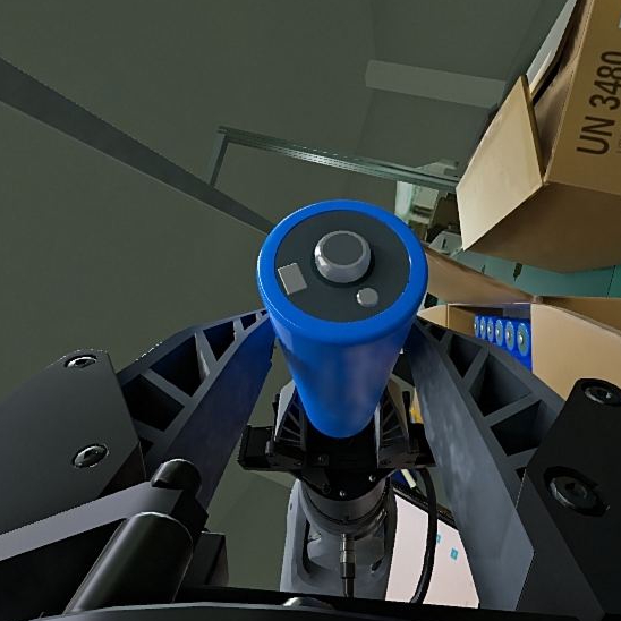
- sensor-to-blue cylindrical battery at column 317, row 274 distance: 3 inches
